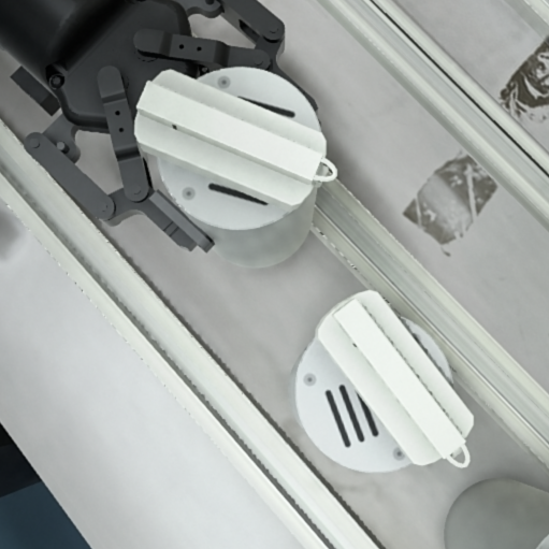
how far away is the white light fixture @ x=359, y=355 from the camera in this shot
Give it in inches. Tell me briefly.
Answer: Roughly 14 in.
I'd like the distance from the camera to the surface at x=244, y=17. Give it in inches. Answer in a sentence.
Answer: I'd estimate 16 in.
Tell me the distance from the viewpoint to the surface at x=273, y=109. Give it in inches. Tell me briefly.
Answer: 14 in, roughly.
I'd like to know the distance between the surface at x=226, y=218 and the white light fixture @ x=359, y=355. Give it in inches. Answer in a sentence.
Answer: I'd say 3 in.
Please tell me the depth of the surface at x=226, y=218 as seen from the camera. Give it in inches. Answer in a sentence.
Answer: The surface at x=226, y=218 sits about 14 in away.
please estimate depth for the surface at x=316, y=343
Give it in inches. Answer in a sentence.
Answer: The depth is 15 in.
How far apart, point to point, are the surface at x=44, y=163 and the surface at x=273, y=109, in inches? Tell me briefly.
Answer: 5 in or so.
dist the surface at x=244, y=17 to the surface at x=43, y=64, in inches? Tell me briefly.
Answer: About 4 in, straight-line.
